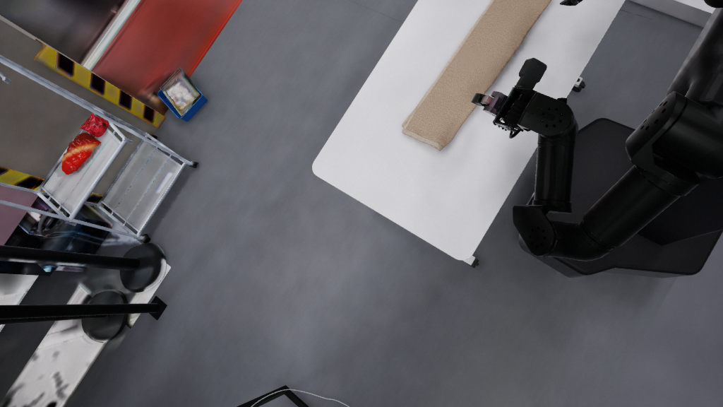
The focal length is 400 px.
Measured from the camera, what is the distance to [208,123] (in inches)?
99.54

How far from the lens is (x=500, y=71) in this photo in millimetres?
1280

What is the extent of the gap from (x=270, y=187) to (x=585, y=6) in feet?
5.59

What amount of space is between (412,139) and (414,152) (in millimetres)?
47

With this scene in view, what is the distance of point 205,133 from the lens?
251.6 centimetres

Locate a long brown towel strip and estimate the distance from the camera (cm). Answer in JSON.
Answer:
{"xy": [509, 26], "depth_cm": 131.1}

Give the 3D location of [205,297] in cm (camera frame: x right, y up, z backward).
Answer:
(-87.9, -52.6, -225.3)

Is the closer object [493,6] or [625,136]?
[493,6]

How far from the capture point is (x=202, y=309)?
2.24 metres

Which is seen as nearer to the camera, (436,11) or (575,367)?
(436,11)

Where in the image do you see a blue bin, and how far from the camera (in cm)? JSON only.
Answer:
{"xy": [186, 96], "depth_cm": 250.8}

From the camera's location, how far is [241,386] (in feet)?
6.83

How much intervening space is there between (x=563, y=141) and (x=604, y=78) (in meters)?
1.44

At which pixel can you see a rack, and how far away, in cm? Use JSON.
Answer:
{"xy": [161, 184], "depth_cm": 240.6}

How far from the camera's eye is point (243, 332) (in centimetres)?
214.8

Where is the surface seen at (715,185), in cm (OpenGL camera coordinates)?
(85.8, 4.4, -97.1)

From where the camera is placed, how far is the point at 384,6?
94.63 inches

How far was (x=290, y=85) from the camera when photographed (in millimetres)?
2439

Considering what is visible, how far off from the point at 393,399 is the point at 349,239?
796 millimetres

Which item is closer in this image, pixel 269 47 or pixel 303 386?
pixel 303 386

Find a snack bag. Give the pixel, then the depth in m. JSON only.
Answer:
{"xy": [79, 150], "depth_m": 2.041}
